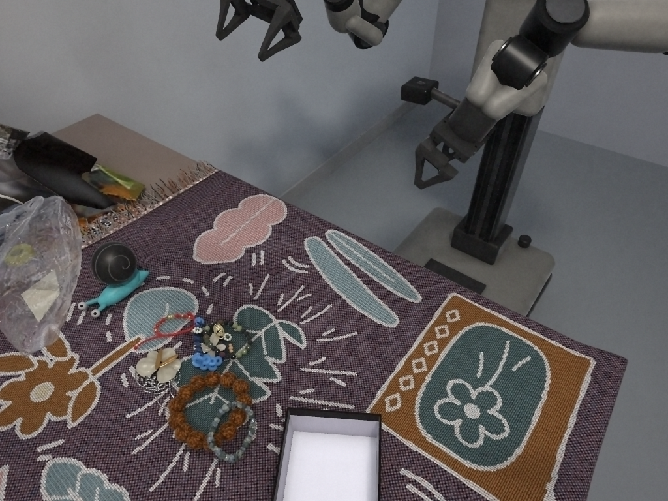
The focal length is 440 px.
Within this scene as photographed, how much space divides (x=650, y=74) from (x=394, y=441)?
2.213m

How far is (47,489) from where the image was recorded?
47.9 centimetres

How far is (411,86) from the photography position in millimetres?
623

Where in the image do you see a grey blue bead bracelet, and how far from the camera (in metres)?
(250, 429), 0.513 metres

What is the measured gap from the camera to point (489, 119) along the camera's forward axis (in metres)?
0.578

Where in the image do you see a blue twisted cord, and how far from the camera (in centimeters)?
(205, 358), 56.7 centimeters

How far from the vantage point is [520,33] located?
56.6cm

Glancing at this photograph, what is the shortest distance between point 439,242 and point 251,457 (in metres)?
1.154

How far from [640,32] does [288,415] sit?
1.991ft

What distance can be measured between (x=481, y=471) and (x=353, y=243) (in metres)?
0.389

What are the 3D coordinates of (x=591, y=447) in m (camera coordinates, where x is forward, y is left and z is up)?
(0.486, -0.286, -0.218)

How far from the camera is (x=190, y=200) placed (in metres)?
0.835

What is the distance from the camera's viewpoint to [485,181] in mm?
1286

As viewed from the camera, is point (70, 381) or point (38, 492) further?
point (70, 381)

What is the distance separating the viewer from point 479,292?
4.435 feet

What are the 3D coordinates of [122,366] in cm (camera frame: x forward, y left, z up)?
(58.5, 28.3, -15.6)

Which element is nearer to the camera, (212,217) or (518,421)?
(518,421)

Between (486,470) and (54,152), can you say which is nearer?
(486,470)

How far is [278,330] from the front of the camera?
2.016ft

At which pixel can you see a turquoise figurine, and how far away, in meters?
[118,270], 0.617 meters

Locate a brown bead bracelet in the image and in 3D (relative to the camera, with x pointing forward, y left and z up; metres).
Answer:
[213,381], at (0.547, 0.150, -0.164)
